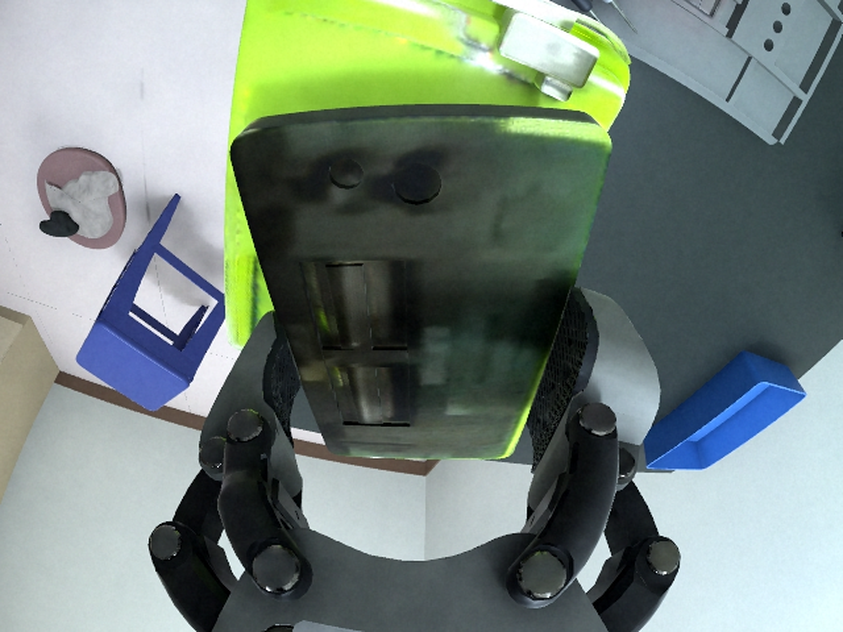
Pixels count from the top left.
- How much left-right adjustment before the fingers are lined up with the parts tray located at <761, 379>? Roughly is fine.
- right: 33cm
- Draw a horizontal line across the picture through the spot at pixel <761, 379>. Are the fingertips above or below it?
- above
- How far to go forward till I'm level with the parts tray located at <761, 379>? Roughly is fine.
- 9cm
